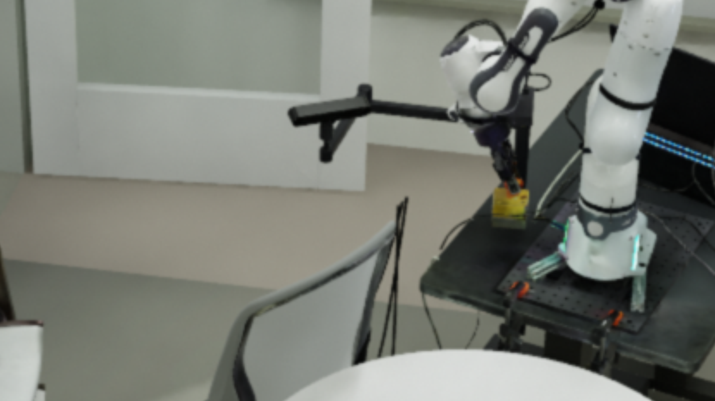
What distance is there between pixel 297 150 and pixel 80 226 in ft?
2.08

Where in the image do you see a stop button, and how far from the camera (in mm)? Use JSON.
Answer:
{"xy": [516, 202], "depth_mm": 4913}

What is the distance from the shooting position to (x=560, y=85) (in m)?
6.66

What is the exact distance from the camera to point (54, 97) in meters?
6.50

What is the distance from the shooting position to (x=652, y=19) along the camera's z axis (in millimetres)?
4457

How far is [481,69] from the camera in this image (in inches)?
184.65

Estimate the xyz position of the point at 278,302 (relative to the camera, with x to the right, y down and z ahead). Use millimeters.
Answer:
(-144, 184, 4290)

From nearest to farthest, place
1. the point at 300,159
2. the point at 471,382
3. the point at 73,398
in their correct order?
the point at 471,382
the point at 73,398
the point at 300,159

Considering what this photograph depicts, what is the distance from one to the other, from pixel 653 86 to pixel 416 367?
28.25 inches

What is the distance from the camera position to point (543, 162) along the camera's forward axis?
5223 millimetres

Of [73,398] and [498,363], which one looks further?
[73,398]

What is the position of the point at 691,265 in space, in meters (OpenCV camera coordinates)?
(0.688, 0.135, 4.884)

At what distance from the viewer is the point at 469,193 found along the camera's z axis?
6.63 m

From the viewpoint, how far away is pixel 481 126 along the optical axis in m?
4.81

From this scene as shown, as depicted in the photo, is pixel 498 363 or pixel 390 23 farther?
pixel 390 23

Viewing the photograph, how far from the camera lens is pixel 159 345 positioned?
5.97 metres

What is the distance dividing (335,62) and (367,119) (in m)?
0.45

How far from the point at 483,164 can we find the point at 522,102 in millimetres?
1946
